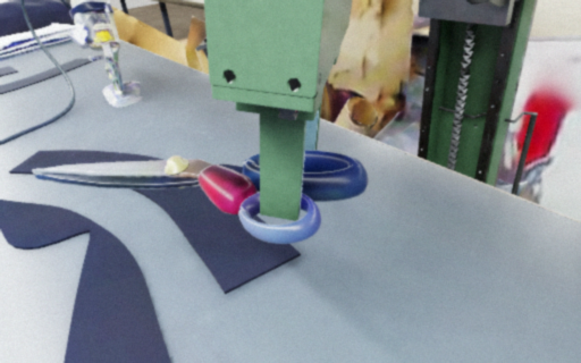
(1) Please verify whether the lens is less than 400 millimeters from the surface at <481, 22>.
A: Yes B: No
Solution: B: No
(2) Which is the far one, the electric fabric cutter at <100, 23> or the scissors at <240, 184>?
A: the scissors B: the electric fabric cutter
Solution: B: the electric fabric cutter
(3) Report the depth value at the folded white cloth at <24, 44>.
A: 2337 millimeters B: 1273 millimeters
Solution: B: 1273 millimeters
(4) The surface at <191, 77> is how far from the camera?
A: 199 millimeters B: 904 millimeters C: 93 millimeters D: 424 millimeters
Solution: B: 904 millimeters
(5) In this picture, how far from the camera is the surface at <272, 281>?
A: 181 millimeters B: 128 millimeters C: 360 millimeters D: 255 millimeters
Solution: C: 360 millimeters
